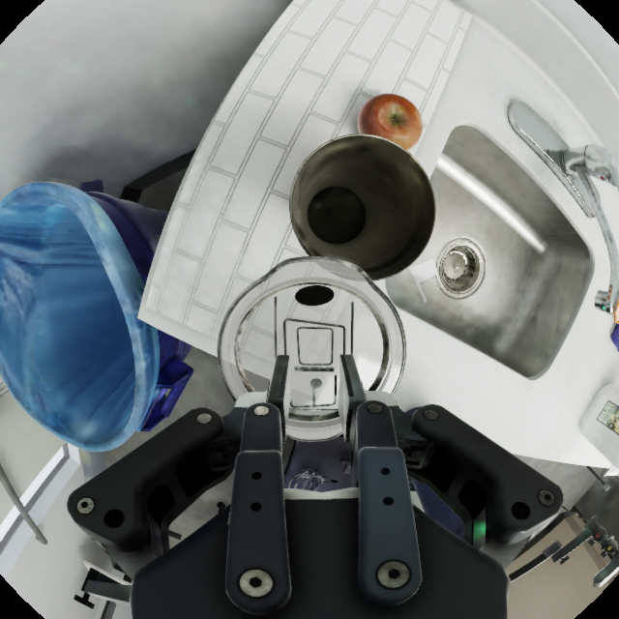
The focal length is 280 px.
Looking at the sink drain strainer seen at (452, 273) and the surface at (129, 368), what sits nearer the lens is the sink drain strainer seen at (452, 273).
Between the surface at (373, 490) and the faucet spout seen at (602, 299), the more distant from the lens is the faucet spout seen at (602, 299).
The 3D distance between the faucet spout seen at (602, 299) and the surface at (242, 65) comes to 78 cm.
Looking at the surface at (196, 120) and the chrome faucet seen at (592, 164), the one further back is the surface at (196, 120).
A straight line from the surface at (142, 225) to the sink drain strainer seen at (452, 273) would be 60 cm long.
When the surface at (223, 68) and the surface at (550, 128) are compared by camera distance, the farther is the surface at (223, 68).
